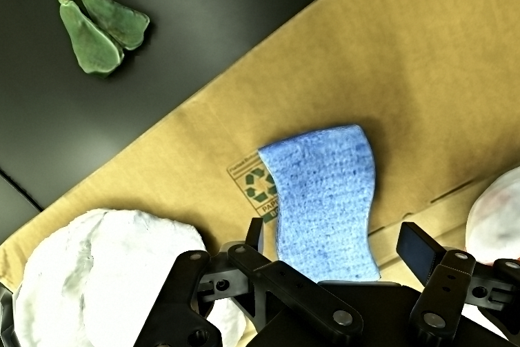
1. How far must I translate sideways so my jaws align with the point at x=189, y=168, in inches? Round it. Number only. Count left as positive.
4
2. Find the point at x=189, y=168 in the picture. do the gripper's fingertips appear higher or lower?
lower
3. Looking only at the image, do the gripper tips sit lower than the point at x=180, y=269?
no
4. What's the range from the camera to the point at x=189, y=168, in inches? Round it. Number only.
7
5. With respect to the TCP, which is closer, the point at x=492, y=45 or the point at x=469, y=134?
point at x=469, y=134
